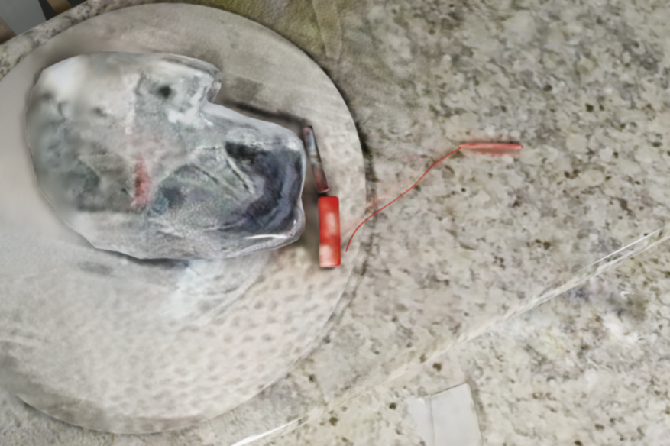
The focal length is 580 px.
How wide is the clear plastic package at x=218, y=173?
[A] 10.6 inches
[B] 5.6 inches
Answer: A
